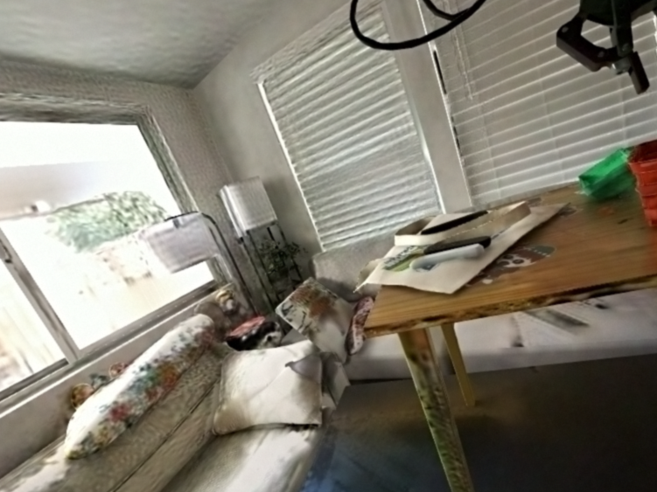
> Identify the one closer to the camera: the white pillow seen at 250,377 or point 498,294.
I'd say point 498,294.
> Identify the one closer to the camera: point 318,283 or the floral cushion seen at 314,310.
I'd say the floral cushion seen at 314,310.
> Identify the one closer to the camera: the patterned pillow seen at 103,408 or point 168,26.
I'd say the patterned pillow seen at 103,408.
